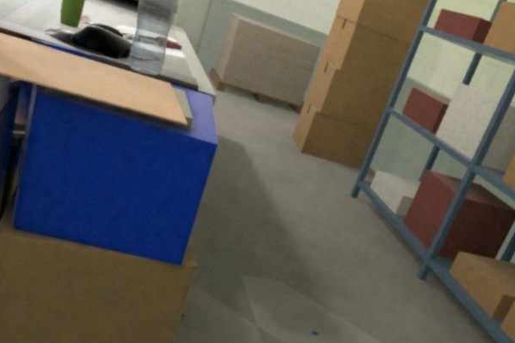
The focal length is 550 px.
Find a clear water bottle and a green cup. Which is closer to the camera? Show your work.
Clear water bottle: at (161, 3), depth ≈ 130.9 cm
Green cup: at (68, 16), depth ≈ 187.8 cm
Comparison: 130.9 < 187.8
Answer: clear water bottle
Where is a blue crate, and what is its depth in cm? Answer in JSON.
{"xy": [105, 163], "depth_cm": 123.5}
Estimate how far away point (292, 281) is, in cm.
269.8
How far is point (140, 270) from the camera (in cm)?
135.7
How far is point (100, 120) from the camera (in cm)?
119.5
